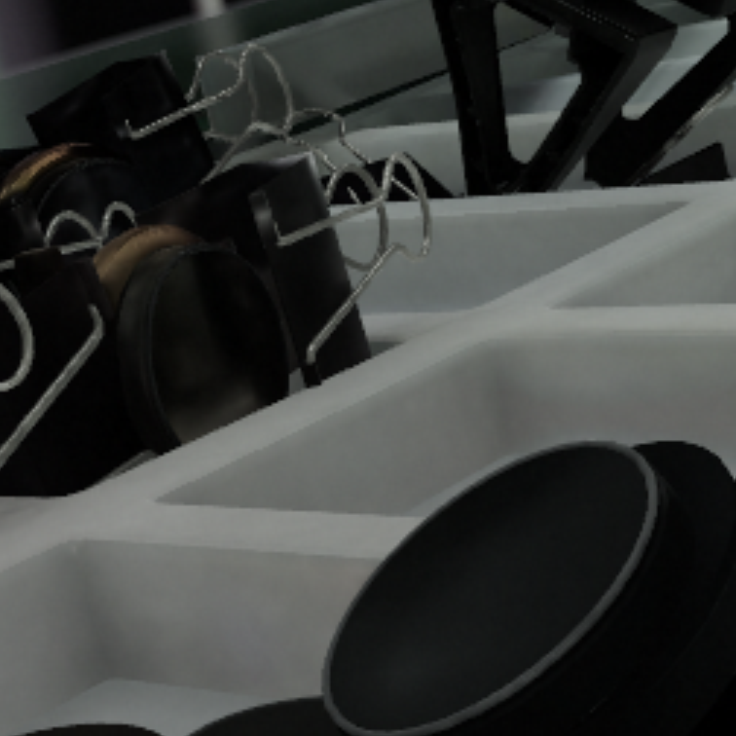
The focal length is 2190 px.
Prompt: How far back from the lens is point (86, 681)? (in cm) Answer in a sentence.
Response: It's 31.1 cm away.

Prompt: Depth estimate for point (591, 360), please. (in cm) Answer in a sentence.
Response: Its depth is about 37.8 cm.

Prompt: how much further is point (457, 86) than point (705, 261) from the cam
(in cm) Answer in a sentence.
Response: Point (457, 86) sits 9.6 cm further back.

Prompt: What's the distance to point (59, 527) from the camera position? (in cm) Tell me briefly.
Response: Estimated at 31.5 cm.

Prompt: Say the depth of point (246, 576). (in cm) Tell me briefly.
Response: 29.0 cm from the camera.

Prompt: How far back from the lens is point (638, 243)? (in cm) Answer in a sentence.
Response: The depth is 44.6 cm.

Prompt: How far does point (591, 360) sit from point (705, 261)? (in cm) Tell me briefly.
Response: Somewhere around 8.1 cm.

